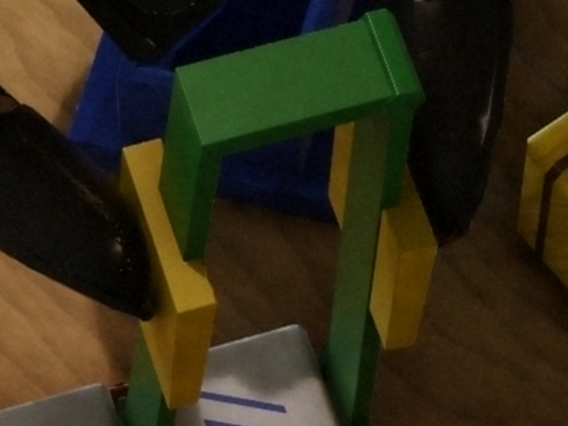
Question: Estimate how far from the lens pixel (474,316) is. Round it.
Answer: The camera sees pixel (474,316) at a depth of 58 cm.

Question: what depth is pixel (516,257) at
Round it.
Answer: The z-distance from the camera to pixel (516,257) is 58 cm.

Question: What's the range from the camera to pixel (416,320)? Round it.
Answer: From the lens, pixel (416,320) is about 50 cm away.

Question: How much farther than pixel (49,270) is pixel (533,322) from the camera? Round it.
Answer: Depth-wise, pixel (533,322) exceeds pixel (49,270) by 10 cm.

